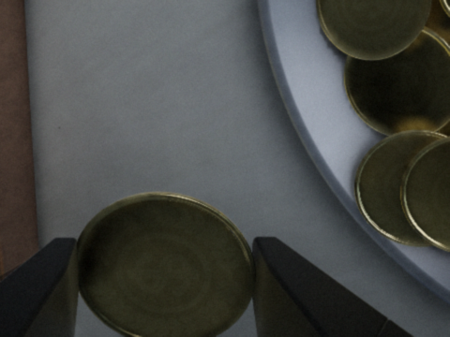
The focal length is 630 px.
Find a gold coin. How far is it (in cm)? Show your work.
Location: (145, 280)
Endpoints: (78, 264), (254, 264)
Size in pixels = 254 - 78 = 176 px
Real size ≈ 3.2 cm
Depth = focal length × real size / size in pixels = 630 × 3.2 / 176 = 11.5 cm
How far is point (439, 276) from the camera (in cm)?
17.7
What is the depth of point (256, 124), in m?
0.226
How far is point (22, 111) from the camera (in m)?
0.325
